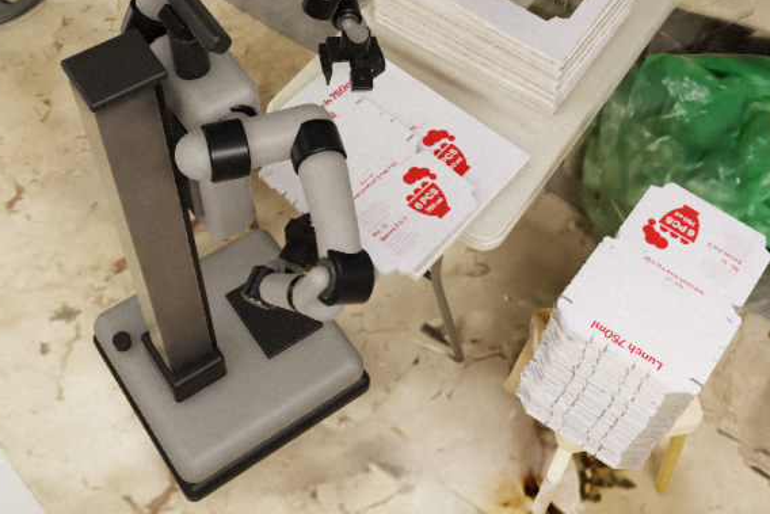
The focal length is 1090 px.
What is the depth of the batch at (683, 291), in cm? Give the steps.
Real span ≈ 28.4 cm
Edge pixels: (603, 240), (737, 326)
Span in the image = √((737 − 603)² + (326 − 240)²) = 159 px
Distance from the camera = focal length × real span / span in the image = 1090 × 28.4 / 159 = 194.7 cm
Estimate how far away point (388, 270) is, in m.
2.040
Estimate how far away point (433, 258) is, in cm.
208.6
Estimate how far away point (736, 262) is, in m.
2.043
